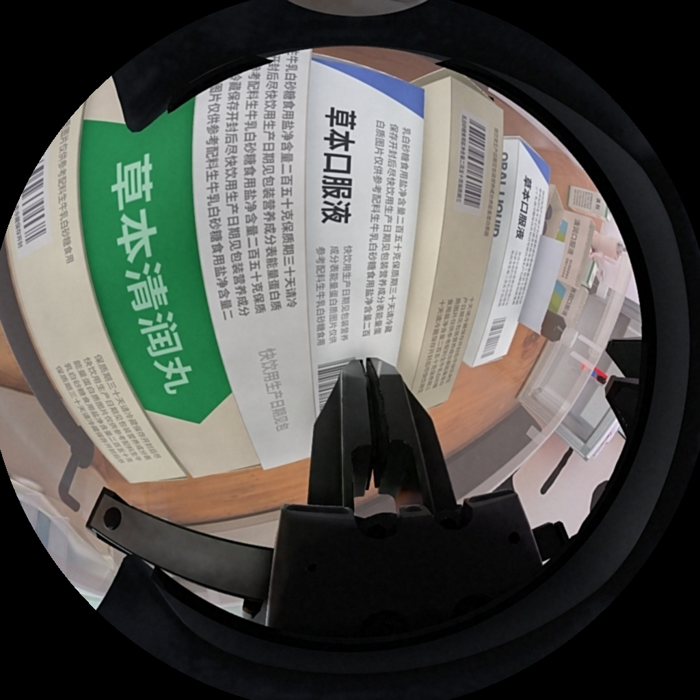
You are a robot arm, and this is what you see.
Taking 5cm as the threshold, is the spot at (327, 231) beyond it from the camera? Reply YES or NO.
YES.

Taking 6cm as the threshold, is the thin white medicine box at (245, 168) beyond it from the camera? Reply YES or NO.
NO.

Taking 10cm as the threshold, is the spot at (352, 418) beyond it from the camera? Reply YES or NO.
NO.

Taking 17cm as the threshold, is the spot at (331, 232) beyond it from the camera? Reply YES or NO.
NO.

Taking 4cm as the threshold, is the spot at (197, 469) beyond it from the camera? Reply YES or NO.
YES.

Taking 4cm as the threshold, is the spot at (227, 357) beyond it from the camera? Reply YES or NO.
YES.

